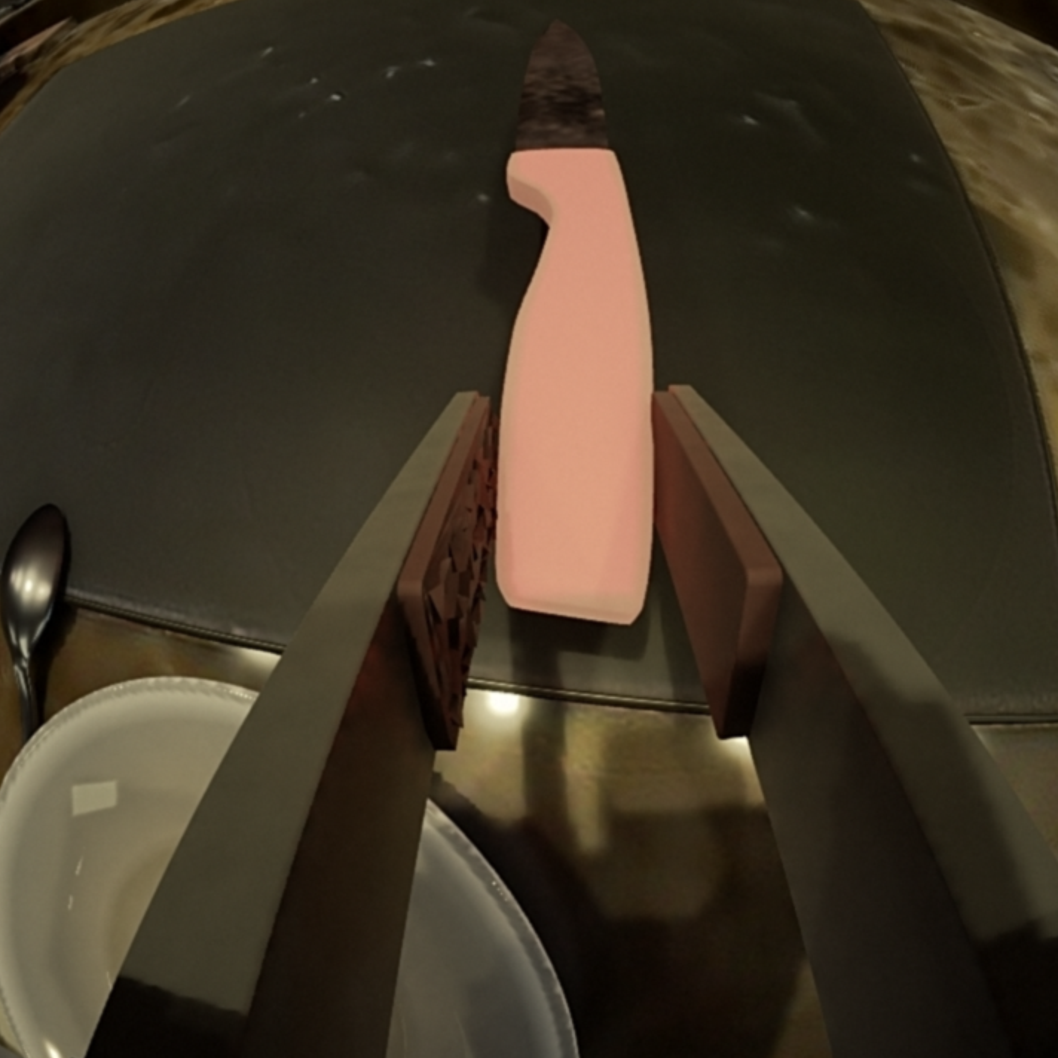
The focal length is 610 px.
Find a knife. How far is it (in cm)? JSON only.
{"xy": [563, 465], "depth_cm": 9.1}
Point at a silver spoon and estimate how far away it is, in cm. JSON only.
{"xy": [43, 547], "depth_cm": 12.6}
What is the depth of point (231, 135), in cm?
18.8
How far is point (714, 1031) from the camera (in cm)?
10.3
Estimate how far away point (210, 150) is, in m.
0.186
